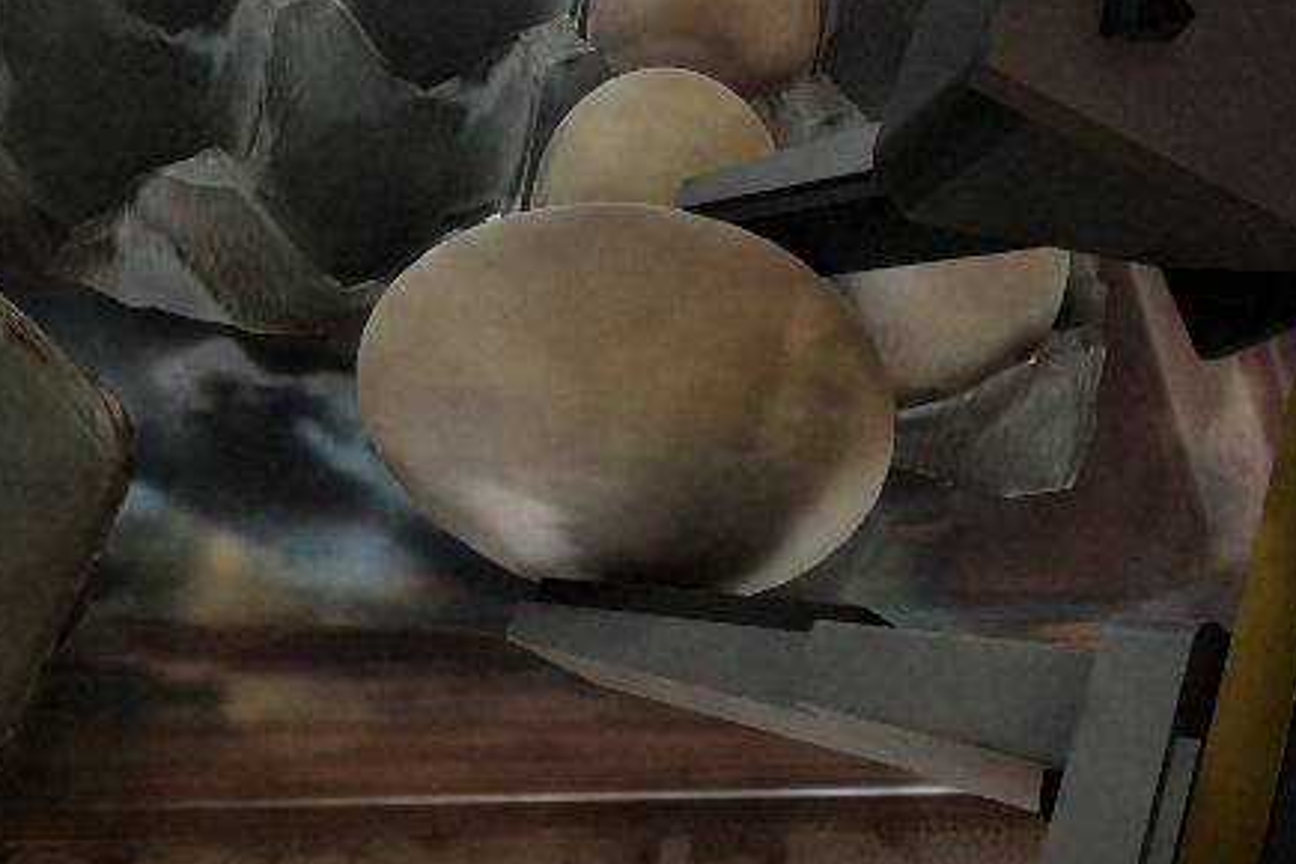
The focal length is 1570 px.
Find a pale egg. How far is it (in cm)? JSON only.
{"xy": [659, 394], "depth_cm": 14.5}
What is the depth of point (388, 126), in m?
0.29
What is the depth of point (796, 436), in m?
0.15
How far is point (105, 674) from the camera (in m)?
0.25
